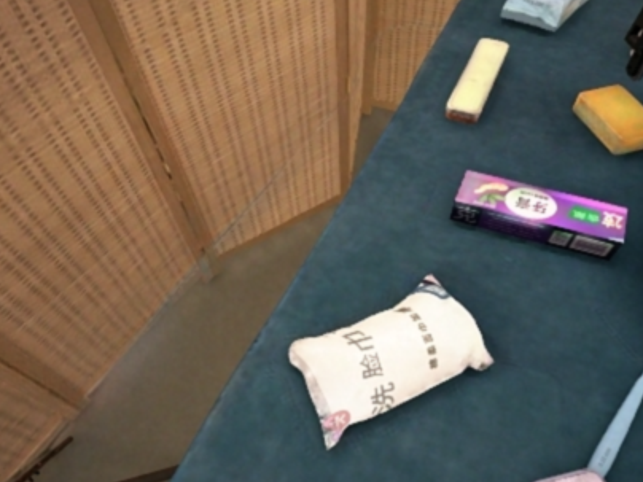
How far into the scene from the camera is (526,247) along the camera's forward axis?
568 millimetres

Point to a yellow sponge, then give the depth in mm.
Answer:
(626, 112), 655 mm

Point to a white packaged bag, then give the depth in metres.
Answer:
[406, 334], 0.463 metres

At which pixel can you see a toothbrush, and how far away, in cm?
(610,447), 42.5 cm

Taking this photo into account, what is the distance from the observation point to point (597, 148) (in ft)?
2.161

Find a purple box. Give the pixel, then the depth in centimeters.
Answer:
(605, 220), 53.8 centimeters

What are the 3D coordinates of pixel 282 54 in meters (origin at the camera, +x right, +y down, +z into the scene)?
(-0.088, -0.421, 1.080)

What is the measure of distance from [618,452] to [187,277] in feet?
3.842

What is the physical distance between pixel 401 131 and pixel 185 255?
2.730ft

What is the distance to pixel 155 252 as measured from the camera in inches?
48.34

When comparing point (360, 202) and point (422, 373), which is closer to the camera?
point (422, 373)

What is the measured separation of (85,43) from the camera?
2.736 feet

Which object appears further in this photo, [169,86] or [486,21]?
[169,86]

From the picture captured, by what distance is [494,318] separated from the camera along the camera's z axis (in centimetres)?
51.5

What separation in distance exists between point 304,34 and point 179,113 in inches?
13.10

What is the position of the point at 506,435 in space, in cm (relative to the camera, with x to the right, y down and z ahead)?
(17.5, 18.4, 44.5)

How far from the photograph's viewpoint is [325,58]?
115.1cm

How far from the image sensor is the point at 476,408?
0.461 m

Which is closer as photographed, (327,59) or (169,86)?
(169,86)

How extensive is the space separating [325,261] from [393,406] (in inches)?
7.60

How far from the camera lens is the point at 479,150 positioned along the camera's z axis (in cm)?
67.0
